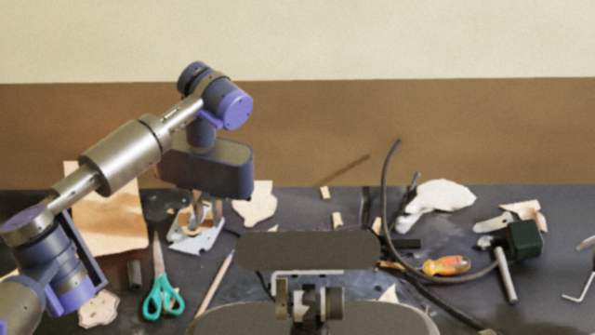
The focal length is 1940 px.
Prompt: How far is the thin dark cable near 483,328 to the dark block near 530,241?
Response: about 0.17 m

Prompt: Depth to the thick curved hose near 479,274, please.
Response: about 3.01 m

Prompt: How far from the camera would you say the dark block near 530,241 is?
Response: about 3.02 m

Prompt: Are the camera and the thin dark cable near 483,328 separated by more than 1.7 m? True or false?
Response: true

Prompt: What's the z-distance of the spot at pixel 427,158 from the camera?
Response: about 3.23 m

